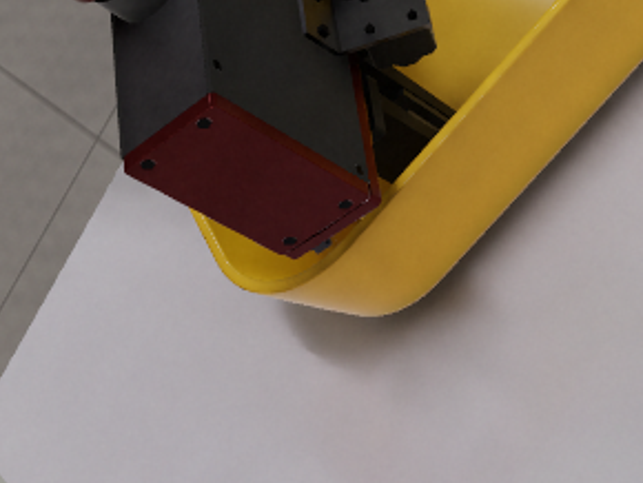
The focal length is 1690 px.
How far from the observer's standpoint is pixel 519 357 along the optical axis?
63.3 centimetres

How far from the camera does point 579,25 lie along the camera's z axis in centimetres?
60.4

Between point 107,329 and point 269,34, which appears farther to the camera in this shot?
point 107,329

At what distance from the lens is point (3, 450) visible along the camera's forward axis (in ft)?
2.765

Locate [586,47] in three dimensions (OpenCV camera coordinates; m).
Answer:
(0.095, -0.069, 0.615)

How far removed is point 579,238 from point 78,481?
0.286m

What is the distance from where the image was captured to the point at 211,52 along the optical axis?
1.813 ft

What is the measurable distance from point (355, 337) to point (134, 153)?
173 mm

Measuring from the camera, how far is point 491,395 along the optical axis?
0.636m

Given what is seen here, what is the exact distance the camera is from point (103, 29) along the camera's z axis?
2367 millimetres

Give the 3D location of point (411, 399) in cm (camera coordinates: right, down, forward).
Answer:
(3.5, 6.2, 66.3)

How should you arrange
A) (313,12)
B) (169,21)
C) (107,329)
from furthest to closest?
(107,329)
(313,12)
(169,21)

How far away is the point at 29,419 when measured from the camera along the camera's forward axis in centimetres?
83.7

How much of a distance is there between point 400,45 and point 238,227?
92 mm

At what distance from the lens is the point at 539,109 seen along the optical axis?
62.5cm

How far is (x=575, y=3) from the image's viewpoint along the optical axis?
23.43 inches

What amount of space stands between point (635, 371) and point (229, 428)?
205mm

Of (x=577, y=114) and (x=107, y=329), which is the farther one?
(x=107, y=329)

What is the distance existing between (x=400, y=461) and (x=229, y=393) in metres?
0.112

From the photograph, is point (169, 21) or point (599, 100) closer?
point (169, 21)

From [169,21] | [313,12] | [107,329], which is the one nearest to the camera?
[169,21]

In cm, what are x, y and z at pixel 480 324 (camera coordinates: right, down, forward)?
(6.1, 3.2, 65.3)

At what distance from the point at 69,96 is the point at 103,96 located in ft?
0.265
